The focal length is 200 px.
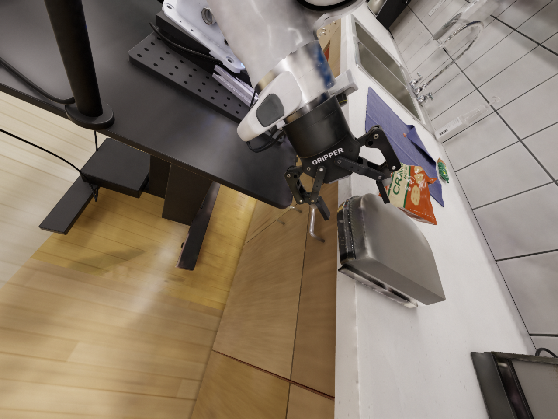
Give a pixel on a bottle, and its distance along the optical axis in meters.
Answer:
(440, 135), 0.929 meters

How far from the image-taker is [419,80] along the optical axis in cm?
120.3

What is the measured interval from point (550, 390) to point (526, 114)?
919 millimetres

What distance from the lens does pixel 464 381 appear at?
0.312 metres

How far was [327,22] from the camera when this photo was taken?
22.4cm

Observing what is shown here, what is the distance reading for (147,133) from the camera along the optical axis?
0.302 metres

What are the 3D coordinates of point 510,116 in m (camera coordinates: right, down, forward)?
(0.897, -0.362, 0.778)

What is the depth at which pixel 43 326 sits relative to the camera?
66.0cm

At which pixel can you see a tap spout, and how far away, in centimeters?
(456, 33), 87.2 centimeters

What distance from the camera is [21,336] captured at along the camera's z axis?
2.064ft

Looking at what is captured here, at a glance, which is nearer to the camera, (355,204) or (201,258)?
(355,204)

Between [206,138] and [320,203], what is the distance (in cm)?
23.0

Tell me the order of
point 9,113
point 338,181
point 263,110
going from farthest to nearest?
point 9,113, point 338,181, point 263,110

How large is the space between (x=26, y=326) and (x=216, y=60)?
38.71 inches

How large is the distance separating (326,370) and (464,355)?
0.242 metres

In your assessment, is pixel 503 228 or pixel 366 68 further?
pixel 366 68

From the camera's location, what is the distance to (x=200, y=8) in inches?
14.00

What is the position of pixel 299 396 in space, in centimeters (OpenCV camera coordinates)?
(3.4, 30.7, 33.1)

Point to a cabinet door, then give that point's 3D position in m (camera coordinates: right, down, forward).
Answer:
(263, 266), at (-0.054, 0.197, 0.695)

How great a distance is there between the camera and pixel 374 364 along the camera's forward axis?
24.0cm
